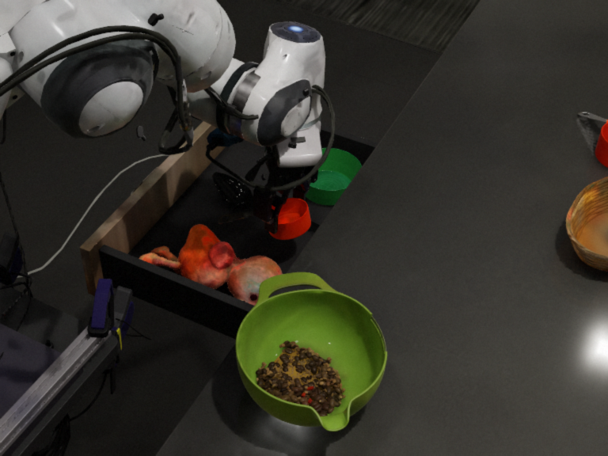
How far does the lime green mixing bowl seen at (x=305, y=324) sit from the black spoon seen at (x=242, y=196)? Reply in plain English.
It comes to 0.47 m.

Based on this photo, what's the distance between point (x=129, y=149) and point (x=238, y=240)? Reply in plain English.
Approximately 1.50 m.

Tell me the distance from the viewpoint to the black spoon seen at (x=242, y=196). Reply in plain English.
Its depth is about 1.61 m.

